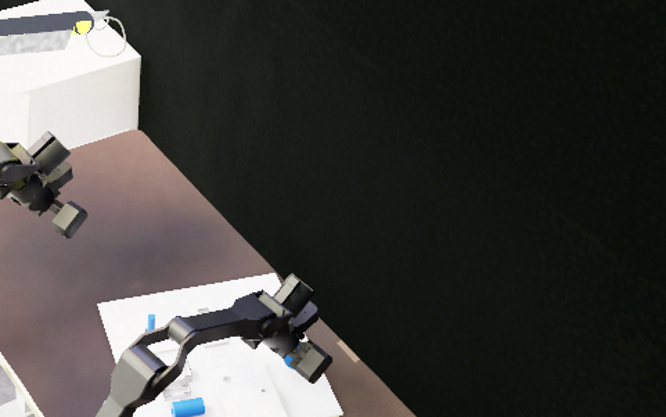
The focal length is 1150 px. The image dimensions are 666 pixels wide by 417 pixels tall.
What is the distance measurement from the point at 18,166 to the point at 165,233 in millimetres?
554

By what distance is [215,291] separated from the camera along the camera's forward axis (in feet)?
7.809

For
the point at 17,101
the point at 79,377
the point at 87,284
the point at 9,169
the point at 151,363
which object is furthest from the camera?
the point at 17,101

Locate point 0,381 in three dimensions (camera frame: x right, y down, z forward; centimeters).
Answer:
(-92.4, 48.2, 317.6)

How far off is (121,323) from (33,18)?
68.7cm

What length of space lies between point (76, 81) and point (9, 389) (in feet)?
2.913

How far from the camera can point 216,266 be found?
2.445 metres

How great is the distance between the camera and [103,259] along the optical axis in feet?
7.906

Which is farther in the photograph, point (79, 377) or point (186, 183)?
point (186, 183)

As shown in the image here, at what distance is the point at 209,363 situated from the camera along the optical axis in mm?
2234

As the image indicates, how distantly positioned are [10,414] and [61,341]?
0.938 meters

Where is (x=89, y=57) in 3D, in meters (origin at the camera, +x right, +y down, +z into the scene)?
(-0.712, -0.441, 3.324)

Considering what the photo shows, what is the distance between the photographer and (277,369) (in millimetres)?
2250

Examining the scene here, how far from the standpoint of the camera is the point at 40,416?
209.1 cm

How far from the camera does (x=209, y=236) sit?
8.241ft

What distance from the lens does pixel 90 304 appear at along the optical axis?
91.00 inches

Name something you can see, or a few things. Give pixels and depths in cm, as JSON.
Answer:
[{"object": "light stand", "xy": [9, 31], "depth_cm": 187.5}]
